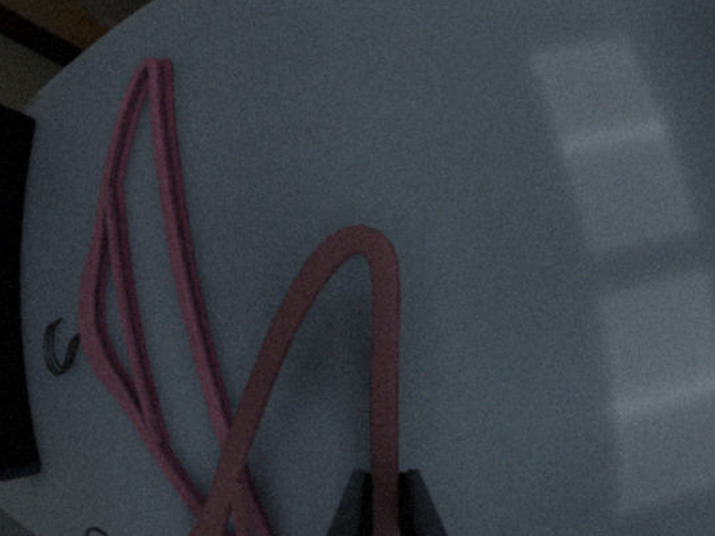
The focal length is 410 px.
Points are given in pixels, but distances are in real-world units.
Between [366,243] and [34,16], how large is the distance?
146.8cm

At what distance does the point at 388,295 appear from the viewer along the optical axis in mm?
137

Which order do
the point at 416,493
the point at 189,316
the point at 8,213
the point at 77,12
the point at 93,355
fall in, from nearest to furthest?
the point at 416,493
the point at 189,316
the point at 93,355
the point at 8,213
the point at 77,12

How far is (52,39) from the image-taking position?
912 millimetres

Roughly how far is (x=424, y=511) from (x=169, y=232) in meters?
0.224

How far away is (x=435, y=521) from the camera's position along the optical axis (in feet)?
0.310

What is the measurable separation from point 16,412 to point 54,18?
1303 millimetres

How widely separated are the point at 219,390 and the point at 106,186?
0.626 ft

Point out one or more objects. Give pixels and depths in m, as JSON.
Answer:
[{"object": "pink hanger", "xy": [277, 338], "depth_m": 0.150}]

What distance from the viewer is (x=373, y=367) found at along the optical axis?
0.446ft

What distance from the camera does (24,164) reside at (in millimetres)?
378

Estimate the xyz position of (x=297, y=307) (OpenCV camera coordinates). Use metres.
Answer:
(-0.022, 0.014, 0.148)

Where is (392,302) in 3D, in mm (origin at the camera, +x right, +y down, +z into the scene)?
(12, 11, 136)

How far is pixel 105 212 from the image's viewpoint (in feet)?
0.931

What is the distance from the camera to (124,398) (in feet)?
0.833

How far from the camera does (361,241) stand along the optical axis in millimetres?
142

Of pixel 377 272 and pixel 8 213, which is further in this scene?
pixel 8 213

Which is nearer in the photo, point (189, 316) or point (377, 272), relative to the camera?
point (377, 272)
